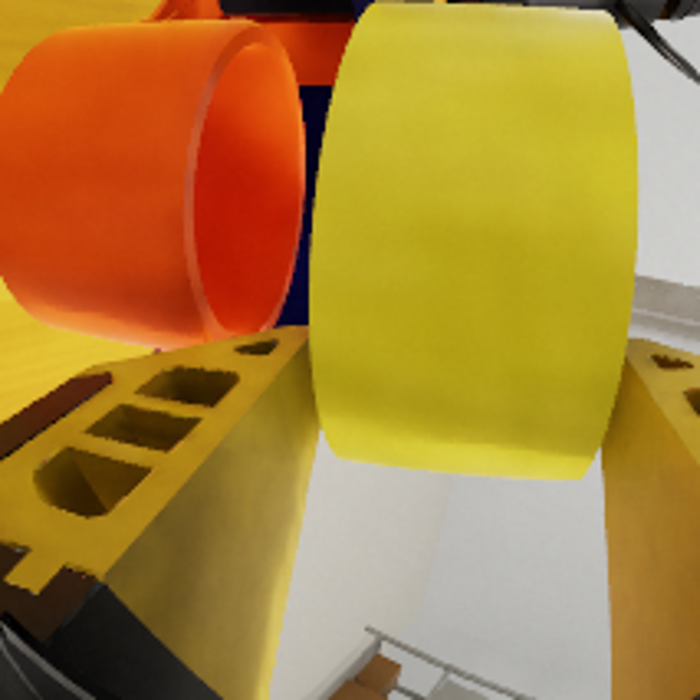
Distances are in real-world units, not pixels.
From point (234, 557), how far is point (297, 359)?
3.0 cm

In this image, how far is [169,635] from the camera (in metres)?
0.055

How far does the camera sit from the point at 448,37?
0.086 meters

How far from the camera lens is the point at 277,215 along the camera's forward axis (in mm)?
163

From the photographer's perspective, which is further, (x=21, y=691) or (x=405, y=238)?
(x=405, y=238)

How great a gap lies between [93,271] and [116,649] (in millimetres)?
78

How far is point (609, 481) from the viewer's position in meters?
0.089

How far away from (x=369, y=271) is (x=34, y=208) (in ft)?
0.219

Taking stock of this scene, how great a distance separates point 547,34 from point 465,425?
0.064 m

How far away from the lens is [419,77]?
0.273 ft

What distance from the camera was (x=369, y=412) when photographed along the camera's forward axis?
9.7 centimetres

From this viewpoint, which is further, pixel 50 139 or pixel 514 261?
pixel 50 139

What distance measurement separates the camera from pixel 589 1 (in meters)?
0.153

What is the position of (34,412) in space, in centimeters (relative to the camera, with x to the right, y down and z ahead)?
(-3.7, 0.9, 6.7)

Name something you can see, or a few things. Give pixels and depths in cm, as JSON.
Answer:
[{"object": "yellow tape roll", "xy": [530, 139], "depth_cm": 7.8}]

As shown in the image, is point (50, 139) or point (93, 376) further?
point (50, 139)

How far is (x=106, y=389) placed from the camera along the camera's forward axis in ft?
0.243

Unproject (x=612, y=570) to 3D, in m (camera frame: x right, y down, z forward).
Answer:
(0.038, 0.036, 0.084)
